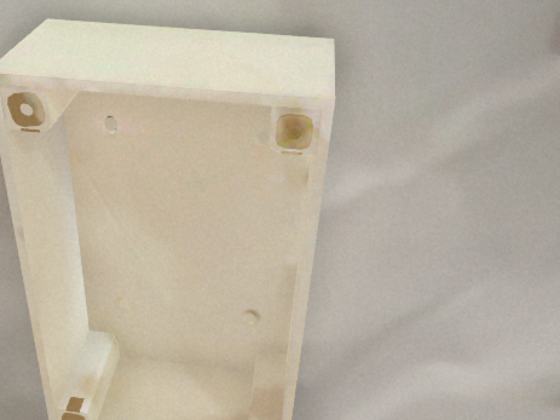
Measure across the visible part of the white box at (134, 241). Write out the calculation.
Actual span: about 6.8 cm
Endpoints: (14, 233), (314, 254)
Span in pixels = sqrt((314 - 14)^2 + (254 - 233)^2) = 301 px
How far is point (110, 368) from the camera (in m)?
0.22
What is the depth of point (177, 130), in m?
0.18
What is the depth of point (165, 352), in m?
0.23
